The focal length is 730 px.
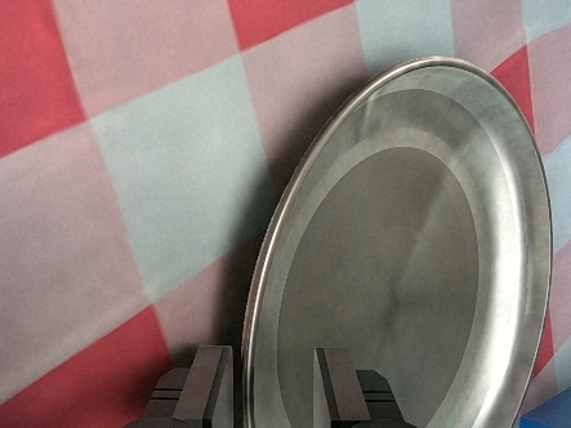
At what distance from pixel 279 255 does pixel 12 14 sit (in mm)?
80

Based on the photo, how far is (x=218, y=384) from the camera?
0.431 ft

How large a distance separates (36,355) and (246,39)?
7.9 centimetres

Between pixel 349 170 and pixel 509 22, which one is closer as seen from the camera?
pixel 349 170

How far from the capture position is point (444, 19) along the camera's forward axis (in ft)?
0.688

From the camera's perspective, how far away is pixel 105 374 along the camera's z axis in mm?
143

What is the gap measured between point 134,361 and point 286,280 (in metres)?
0.044

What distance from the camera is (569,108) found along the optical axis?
276mm

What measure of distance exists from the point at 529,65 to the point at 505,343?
94 millimetres

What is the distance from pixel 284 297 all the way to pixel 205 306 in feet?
0.076

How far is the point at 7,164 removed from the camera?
12.2 centimetres

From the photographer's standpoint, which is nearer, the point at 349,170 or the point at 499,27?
the point at 349,170

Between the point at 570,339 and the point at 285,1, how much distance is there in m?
0.205

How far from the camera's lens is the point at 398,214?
0.205 meters

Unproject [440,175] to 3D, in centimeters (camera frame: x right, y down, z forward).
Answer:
(4.5, -1.1, 21.7)

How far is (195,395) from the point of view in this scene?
0.127m

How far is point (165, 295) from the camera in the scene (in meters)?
0.152

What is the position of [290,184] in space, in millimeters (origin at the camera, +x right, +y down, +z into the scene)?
(1, -6, 153)

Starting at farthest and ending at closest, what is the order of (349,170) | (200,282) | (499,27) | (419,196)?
(499,27), (419,196), (349,170), (200,282)

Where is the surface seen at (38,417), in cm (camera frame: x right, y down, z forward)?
(-4.6, 3.8, 13.3)

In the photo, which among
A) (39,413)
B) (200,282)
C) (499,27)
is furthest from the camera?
(499,27)

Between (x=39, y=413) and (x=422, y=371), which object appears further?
(x=422, y=371)

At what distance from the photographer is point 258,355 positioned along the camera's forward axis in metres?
0.170
